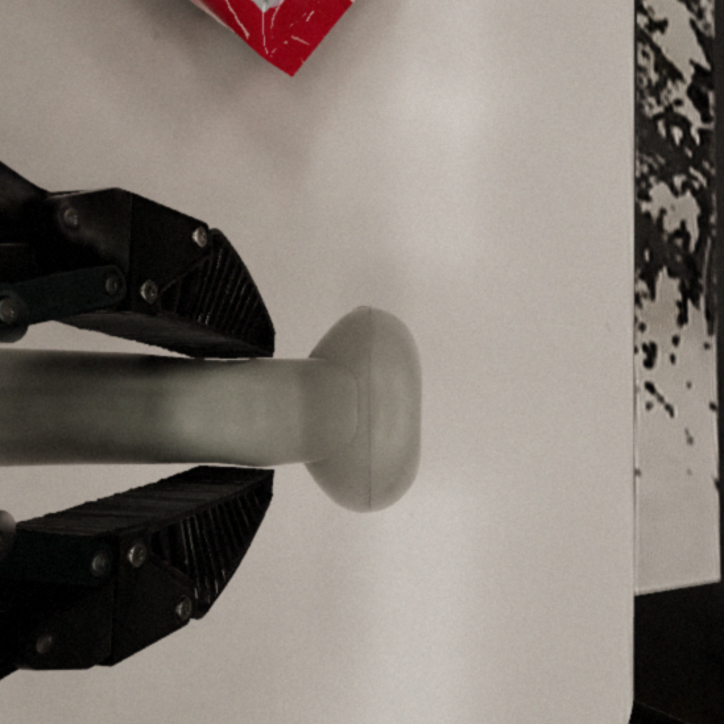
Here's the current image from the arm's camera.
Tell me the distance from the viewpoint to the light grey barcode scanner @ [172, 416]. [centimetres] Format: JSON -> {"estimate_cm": 16.8}
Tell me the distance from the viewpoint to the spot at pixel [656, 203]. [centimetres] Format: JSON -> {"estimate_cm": 174.0}
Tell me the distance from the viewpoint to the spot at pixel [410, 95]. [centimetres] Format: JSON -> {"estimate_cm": 41.6}
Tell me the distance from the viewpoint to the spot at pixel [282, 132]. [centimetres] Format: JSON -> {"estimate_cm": 37.0}
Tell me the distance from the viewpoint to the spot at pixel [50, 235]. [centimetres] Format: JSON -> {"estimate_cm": 11.6}
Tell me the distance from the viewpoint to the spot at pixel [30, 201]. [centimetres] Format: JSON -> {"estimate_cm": 11.8}
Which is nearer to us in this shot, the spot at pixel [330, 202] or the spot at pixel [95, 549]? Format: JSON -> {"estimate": "spot at pixel [95, 549]"}
